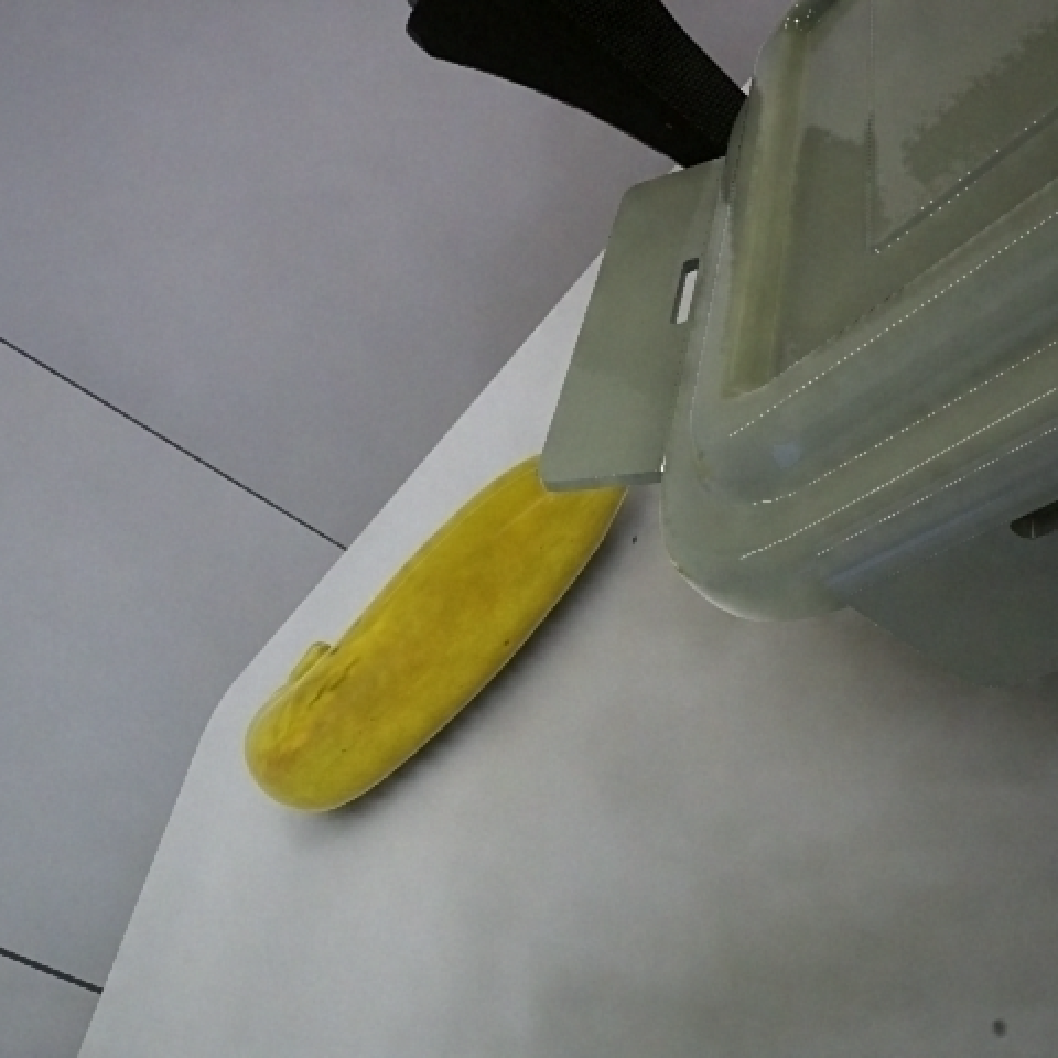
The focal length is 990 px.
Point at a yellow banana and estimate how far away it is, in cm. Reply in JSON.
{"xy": [452, 576], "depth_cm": 25.6}
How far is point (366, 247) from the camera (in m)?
0.657
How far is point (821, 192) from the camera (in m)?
0.125
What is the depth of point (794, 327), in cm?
11.1
